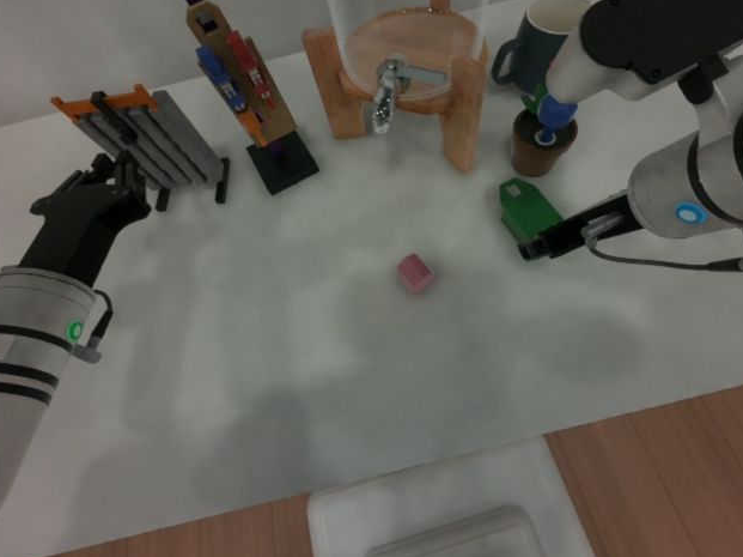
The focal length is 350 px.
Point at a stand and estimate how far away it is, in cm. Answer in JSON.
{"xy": [286, 167], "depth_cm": 45.3}
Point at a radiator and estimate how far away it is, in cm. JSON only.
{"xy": [158, 120], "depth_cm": 35.9}
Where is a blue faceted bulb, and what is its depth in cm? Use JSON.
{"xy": [549, 117], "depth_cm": 34.5}
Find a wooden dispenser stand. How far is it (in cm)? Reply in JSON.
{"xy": [467, 92], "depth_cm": 33.1}
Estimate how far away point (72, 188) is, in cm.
31.1
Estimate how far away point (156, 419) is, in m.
0.36
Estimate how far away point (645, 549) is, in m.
0.84
